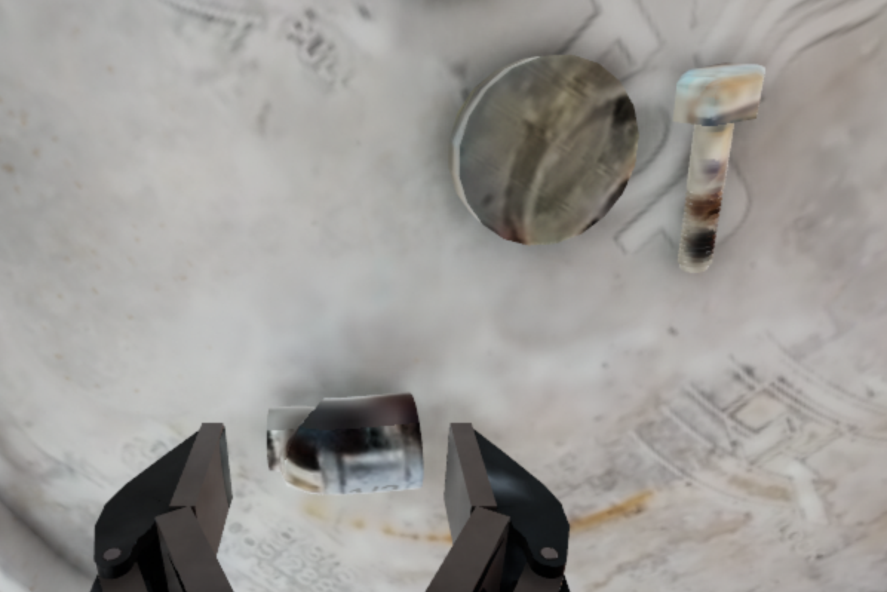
wrist cam: pixel (x=877, y=230) above or below the jaws' center line, how far
(in millimetres) Tell me briefly.
62 millimetres up in the tool frame.
whats the distance gripper tips -> pixel (x=797, y=408)
(in millimetres) Tell me briefly.
Around 148 millimetres to pixel (x=797, y=408).
Robot, how far forward along the approach axis is pixel (x=877, y=230) from your fingertips? (in millimetres) Tell me briefly.
17 millimetres forward.
State whether pixel (x=877, y=230) appears left or right of the gripper. Tell me briefly.
Pixel (x=877, y=230)? right.
